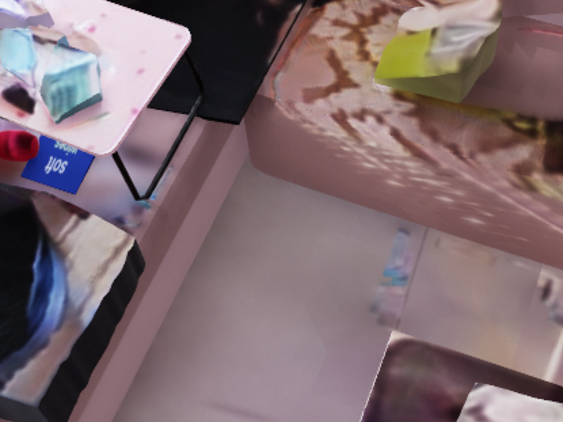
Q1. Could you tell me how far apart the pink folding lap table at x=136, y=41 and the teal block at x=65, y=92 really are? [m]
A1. 0.22

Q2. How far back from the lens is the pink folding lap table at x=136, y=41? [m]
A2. 2.22

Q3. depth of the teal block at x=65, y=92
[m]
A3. 2.13

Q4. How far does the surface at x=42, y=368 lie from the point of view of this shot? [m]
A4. 1.93

